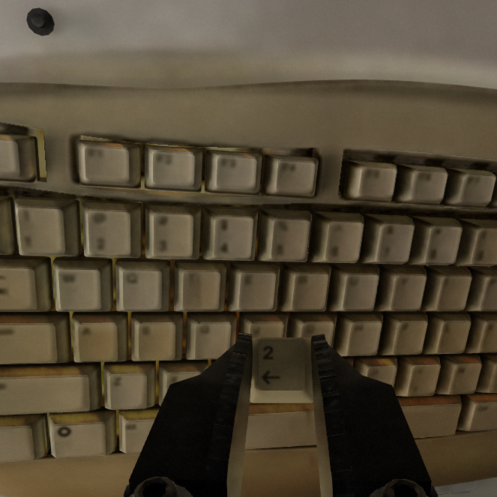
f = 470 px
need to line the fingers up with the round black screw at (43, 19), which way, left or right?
left
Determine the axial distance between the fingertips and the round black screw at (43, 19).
approximately 41 mm
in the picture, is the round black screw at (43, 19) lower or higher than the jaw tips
higher
